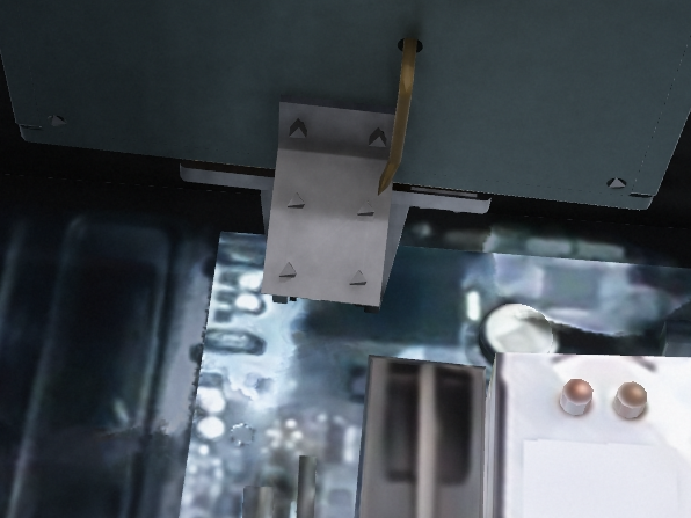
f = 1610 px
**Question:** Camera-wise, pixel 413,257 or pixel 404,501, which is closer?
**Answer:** pixel 404,501

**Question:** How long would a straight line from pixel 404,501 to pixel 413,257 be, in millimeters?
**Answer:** 177

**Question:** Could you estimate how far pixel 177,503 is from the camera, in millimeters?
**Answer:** 440

